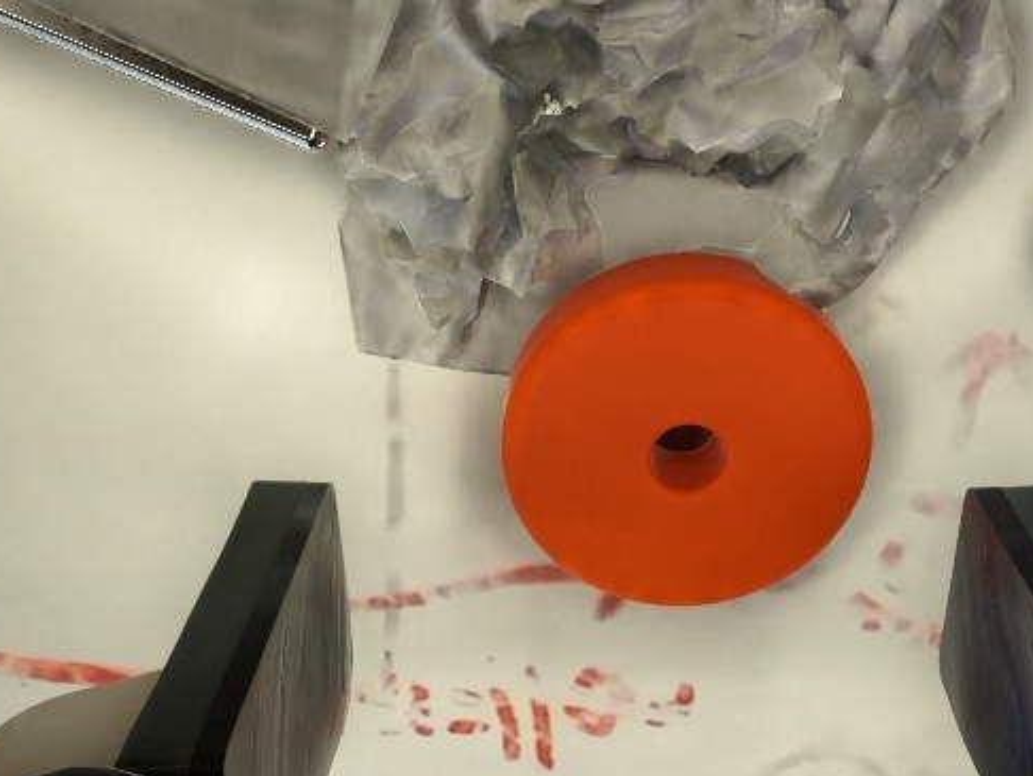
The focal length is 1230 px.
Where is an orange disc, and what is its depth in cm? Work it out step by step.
Location: (653, 507)
Edge pixels: (501, 429), (873, 429)
Size in the image = 873 - 501 = 372 px
Actual size ≈ 3.7 cm
Depth = focal length * actual size / size in the image = 1230 * 3.7 / 372 = 12.2 cm
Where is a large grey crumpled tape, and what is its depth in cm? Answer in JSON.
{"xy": [770, 58], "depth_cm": 11.1}
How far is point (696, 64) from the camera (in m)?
0.110
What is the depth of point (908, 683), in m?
0.147
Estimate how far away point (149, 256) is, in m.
0.123
